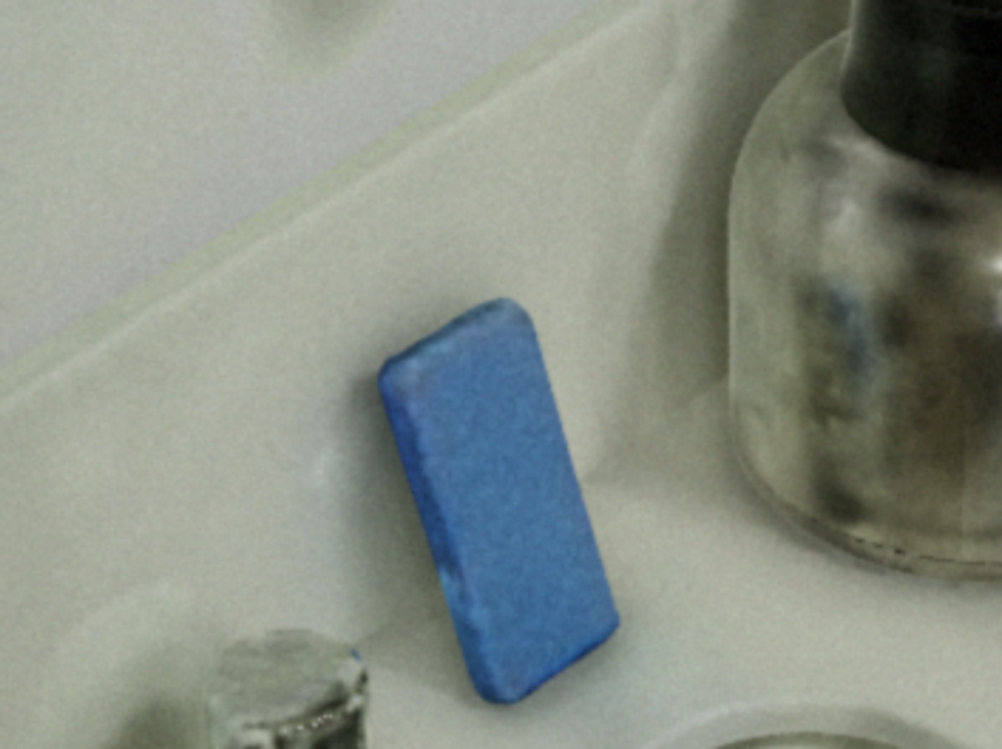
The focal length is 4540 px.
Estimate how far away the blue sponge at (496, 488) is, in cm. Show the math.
Real size ≈ 10.8 cm
Edges: (445, 323), (555, 675)
Size in the image = √((555 − 445)² + (675 − 323)²) = 369 px
Depth = focal length × real size / size in the image = 4540 × 10.8 / 369 = 132.9 cm
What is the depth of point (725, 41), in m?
1.363
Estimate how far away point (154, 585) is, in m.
1.232
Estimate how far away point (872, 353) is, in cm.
130.6
